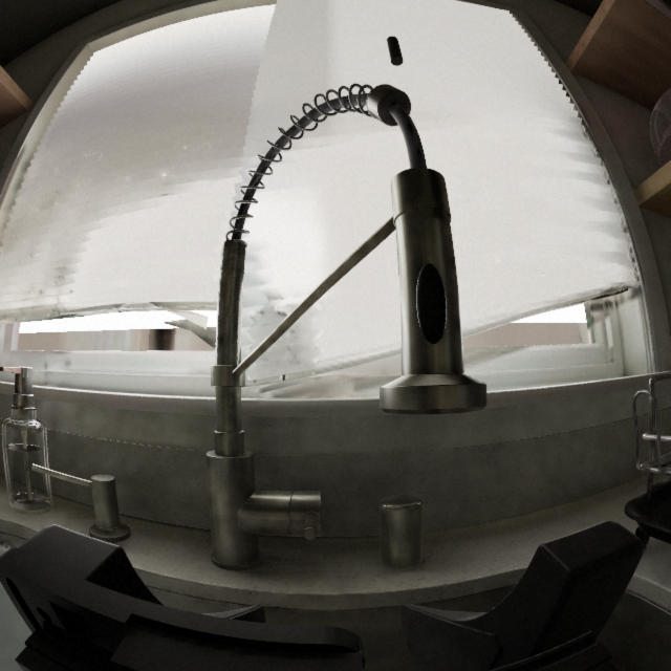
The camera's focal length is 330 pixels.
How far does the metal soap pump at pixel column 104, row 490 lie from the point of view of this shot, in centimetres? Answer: 27.6 centimetres.
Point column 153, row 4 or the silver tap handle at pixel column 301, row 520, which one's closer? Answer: The silver tap handle at pixel column 301, row 520.
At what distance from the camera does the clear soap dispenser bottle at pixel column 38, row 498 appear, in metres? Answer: 0.270 metres.
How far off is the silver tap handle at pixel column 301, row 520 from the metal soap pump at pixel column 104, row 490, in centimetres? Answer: 22.2 centimetres.
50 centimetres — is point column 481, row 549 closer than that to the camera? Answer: Yes.
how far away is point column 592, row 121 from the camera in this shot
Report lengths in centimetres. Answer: 46.7 centimetres.
